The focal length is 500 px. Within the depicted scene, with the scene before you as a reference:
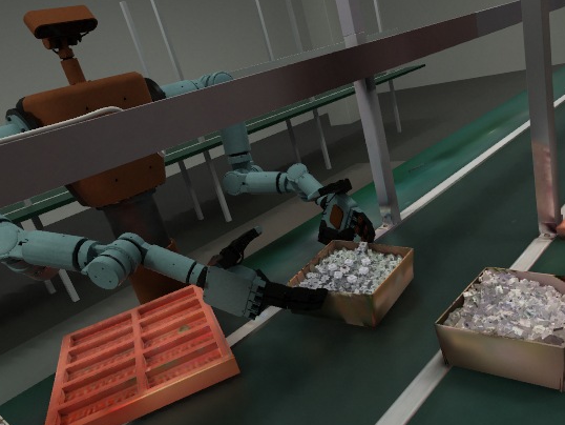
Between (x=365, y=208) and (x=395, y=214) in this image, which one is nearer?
(x=395, y=214)

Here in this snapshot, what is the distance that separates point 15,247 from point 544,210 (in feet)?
3.64

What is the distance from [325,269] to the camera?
1072mm

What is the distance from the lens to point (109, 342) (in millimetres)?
1189

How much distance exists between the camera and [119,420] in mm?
881

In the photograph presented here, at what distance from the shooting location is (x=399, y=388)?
76.6cm

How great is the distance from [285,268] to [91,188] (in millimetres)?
520

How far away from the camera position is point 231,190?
1578 millimetres

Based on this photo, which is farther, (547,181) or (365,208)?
(365,208)

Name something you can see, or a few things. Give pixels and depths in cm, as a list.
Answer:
- cardboard box [359, 307]: 94.6 cm

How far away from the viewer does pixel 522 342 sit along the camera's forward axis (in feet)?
2.14

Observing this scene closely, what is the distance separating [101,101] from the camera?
1.30m

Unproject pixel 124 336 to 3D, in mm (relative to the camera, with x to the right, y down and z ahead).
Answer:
(-366, 293, 1197)

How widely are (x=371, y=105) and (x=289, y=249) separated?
46.7 cm

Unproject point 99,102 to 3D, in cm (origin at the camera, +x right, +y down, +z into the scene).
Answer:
(-43.5, -25.8, 129.8)

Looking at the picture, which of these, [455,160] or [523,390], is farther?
[455,160]

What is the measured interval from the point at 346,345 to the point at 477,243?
1.554ft

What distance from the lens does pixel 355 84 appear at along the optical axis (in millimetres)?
1345
